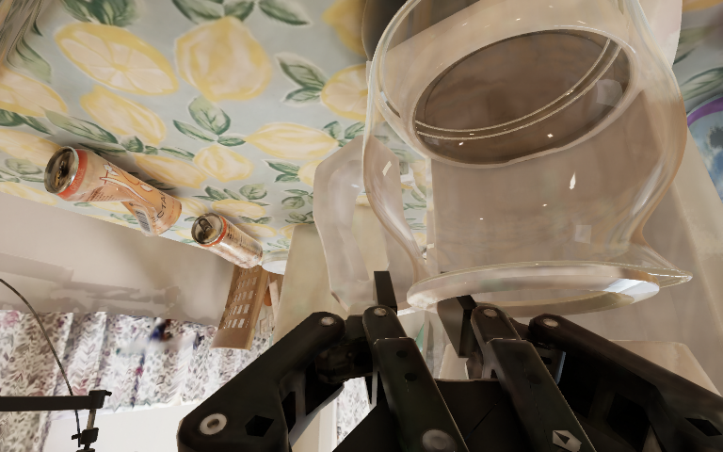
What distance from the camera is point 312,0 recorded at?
0.745 feet

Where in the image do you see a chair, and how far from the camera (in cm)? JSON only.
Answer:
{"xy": [223, 340], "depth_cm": 150.2}

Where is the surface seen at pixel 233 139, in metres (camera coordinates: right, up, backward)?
(-0.136, 0.092, -0.376)

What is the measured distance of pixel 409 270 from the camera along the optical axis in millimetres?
196

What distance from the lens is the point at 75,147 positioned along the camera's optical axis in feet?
1.293

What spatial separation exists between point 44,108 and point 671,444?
1.561ft

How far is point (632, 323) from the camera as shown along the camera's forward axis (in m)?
0.224

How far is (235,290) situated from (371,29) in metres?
1.749

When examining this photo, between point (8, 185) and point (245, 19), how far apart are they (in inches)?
18.87

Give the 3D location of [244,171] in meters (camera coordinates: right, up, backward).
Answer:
(-0.147, 0.068, -0.440)

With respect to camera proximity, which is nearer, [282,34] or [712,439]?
[712,439]

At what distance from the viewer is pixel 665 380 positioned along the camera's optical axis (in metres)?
0.092

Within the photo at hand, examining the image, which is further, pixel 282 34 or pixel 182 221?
pixel 182 221

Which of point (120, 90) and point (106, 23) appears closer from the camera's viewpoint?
point (106, 23)

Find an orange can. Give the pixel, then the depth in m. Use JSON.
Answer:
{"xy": [74, 182], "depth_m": 0.372}

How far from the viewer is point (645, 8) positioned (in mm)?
181

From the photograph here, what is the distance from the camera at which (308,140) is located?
1.234 feet

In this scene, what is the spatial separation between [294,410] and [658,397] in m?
0.094

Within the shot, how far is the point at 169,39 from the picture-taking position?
257 millimetres
